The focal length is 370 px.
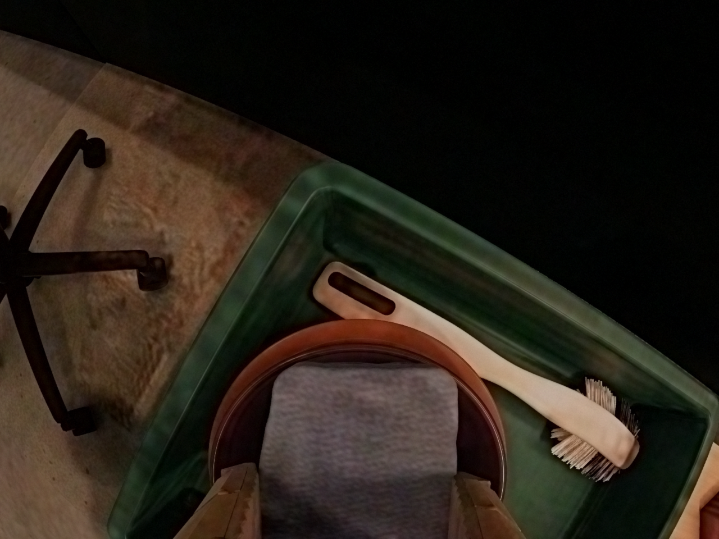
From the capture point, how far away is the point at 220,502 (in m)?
0.083

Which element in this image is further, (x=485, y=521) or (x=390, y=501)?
(x=390, y=501)

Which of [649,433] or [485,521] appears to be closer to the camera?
[485,521]

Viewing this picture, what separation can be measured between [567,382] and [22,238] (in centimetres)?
92.6

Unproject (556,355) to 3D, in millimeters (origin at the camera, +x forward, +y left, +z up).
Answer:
(237, -141, -62)

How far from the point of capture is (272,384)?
6.97 inches

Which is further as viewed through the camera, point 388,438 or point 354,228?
point 354,228

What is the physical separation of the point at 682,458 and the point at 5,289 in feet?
3.357

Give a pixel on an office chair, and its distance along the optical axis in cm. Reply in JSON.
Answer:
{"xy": [28, 266], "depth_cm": 53.9}

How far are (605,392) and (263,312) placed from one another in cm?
24.3

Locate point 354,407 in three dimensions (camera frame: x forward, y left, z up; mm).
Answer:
(124, 2, -48)

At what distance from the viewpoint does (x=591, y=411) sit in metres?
0.204

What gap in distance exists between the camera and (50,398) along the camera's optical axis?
0.534 metres

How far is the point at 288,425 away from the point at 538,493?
220 millimetres

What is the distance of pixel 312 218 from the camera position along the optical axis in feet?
0.656

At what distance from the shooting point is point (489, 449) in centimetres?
16.0

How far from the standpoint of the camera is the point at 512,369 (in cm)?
21.3

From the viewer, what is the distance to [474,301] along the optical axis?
231 millimetres
